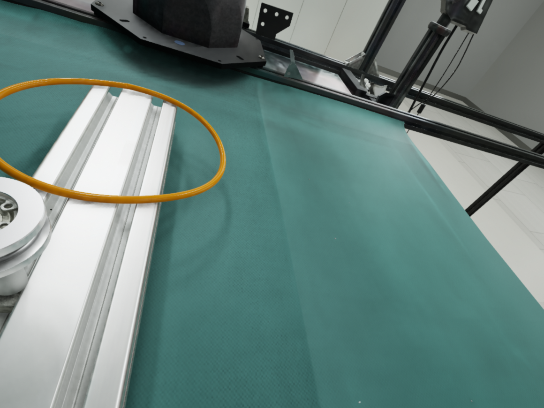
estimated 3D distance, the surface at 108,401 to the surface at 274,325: 8.7 cm.
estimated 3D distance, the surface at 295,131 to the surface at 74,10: 28.2 cm.
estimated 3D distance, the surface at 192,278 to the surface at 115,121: 11.8 cm.
